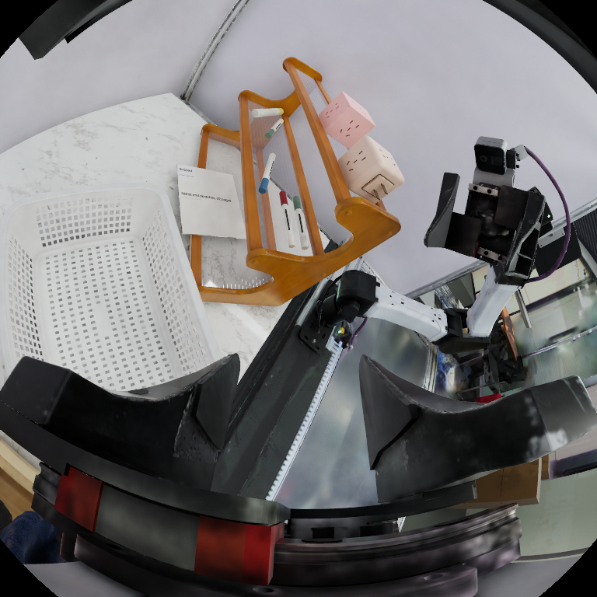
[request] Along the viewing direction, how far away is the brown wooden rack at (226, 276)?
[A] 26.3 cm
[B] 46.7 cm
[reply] [B]
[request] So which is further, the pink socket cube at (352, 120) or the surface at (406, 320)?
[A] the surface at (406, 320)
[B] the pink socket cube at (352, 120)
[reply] [A]
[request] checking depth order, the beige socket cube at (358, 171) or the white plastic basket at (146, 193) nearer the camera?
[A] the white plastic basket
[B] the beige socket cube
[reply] [B]
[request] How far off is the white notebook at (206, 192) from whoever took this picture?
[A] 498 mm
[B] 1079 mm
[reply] [A]
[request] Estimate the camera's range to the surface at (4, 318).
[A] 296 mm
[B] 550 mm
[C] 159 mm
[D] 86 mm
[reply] [C]
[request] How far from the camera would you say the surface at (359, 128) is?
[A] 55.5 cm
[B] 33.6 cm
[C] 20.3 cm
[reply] [B]
